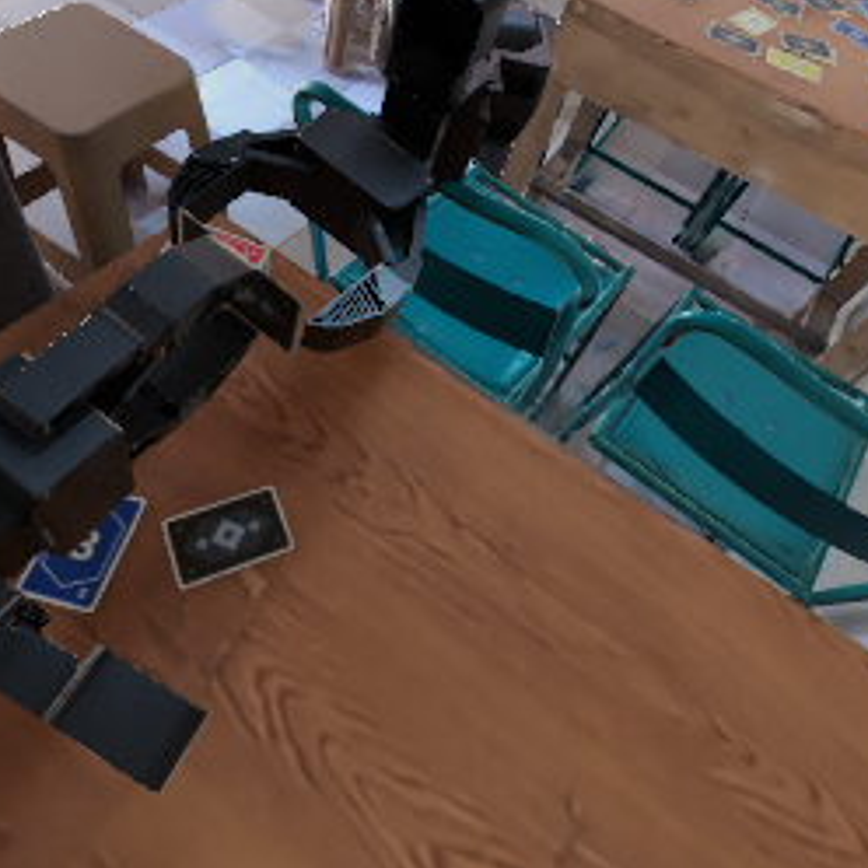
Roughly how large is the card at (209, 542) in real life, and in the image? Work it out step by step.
Physical span ~ 8.3 cm
Endpoints: (168, 556), (282, 518)
Span in the image = sqrt((282 - 168)**2 + (556 - 518)**2) = 120 px
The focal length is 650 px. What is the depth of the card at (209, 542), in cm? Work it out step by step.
Distance from the camera = focal length * physical span / span in the image = 650 * 8.3 / 120 = 45.0 cm
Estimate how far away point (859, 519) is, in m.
0.618
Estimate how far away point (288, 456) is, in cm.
52.1
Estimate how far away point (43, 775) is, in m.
0.384
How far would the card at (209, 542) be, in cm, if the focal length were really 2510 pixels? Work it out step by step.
Distance from the camera = focal length * physical span / span in the image = 2510 * 8.3 / 120 = 173.6 cm
